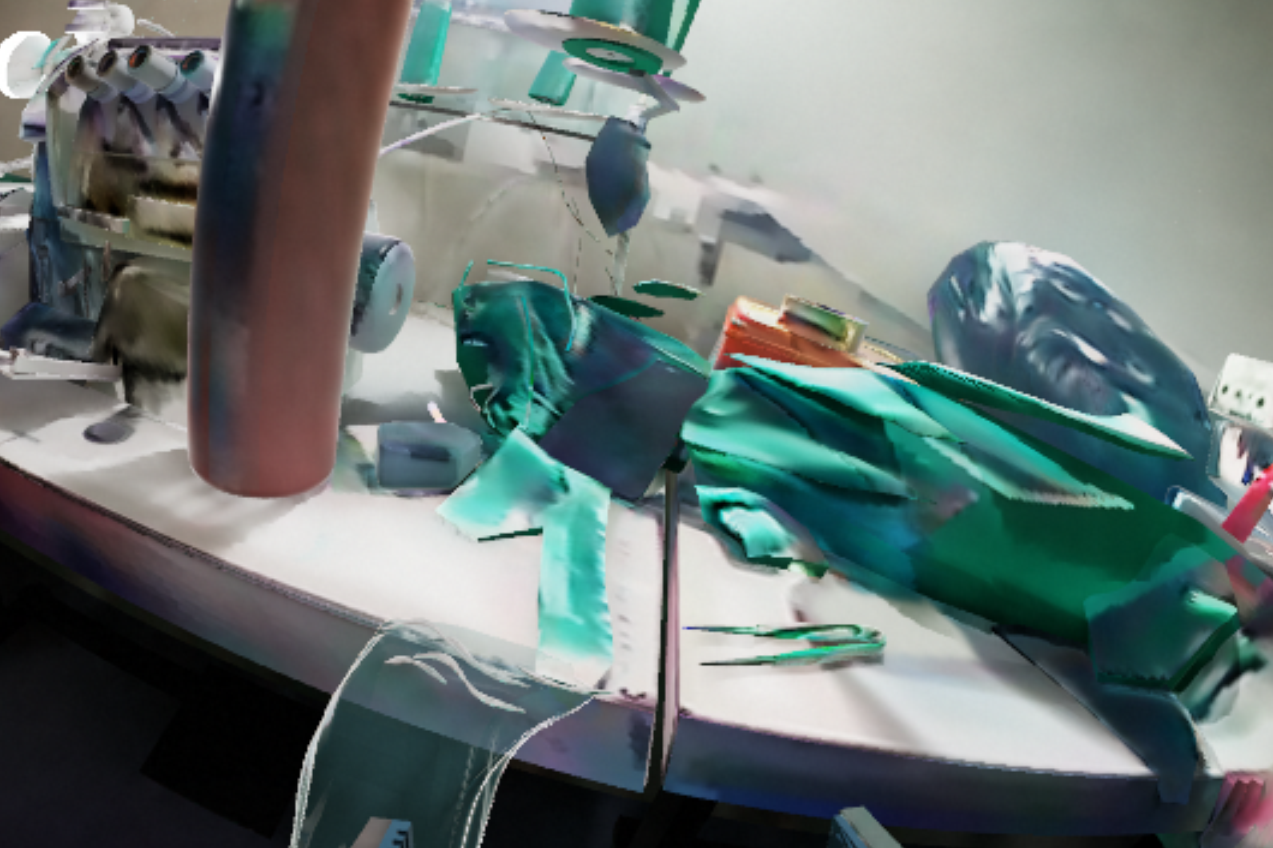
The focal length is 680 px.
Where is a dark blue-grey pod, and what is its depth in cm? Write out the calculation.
Pixel: (620, 212)
Endpoints: (586, 176), (648, 176)
Apparent size = 648 - 586 = 62 px
Real size ≈ 5.9 cm
Depth = focal length × real size / apparent size = 680 × 5.9 / 62 = 64.7 cm
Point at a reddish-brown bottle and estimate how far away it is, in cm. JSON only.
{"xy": [279, 82], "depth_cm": 22.8}
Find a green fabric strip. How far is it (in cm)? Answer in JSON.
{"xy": [570, 536], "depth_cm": 33.9}
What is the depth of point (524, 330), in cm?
47.8
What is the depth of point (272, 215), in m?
0.252
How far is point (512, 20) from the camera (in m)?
0.366
